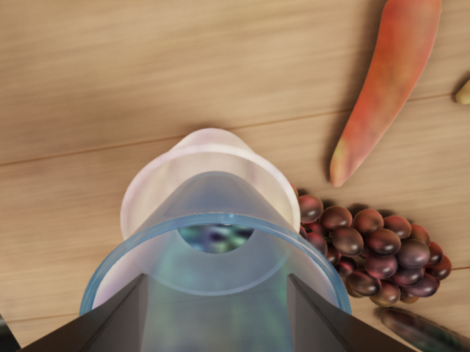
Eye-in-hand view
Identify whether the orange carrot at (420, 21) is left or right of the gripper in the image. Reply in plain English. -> right
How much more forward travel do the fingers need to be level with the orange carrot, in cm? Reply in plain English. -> 5.8 cm from the fingertips.
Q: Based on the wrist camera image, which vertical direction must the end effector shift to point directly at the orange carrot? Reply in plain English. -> Up.
